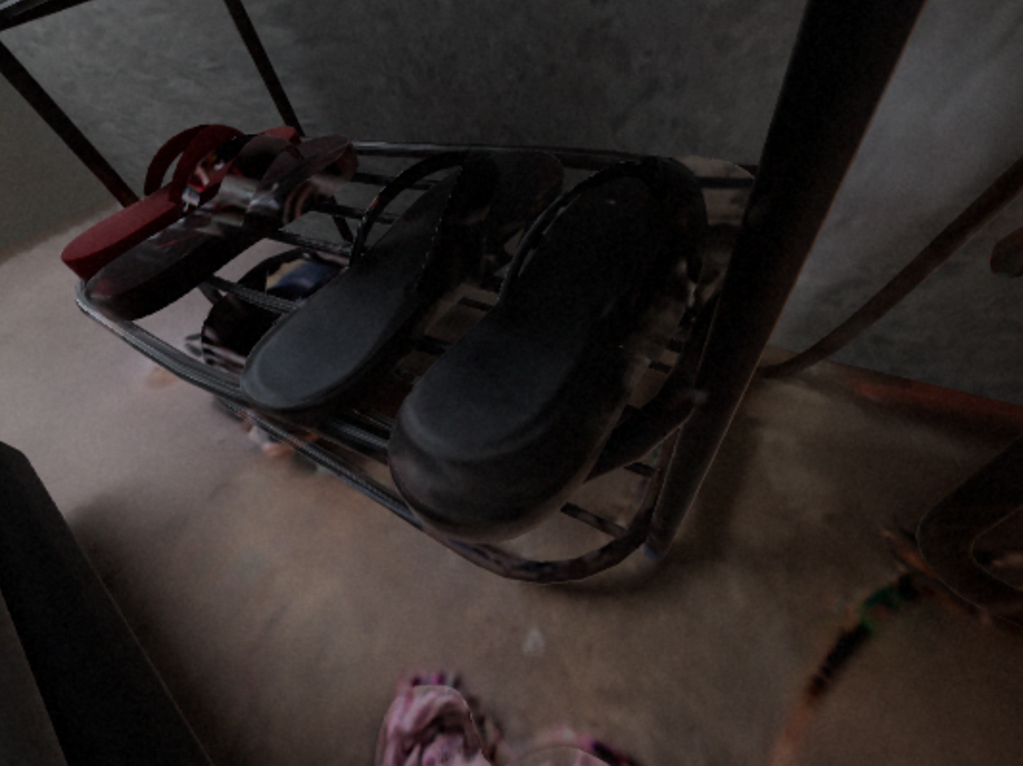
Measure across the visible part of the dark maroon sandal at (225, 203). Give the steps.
Actual size ≈ 26.0 cm
Edges: (86, 297), (330, 134)
Size in pixels = √((330 − 86)² + (297 − 134)²) = 293 px
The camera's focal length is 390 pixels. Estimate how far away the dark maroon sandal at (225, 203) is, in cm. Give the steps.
Depth = focal length × actual size / size in pixels = 390 × 26.0 / 293 = 34.6 cm
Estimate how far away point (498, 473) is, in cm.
13.8
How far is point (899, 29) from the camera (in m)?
0.07
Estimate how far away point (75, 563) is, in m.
0.30
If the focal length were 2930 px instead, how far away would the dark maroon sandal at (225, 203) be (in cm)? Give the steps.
Depth = focal length × actual size / size in pixels = 2930 × 26.0 / 293 = 260.0 cm
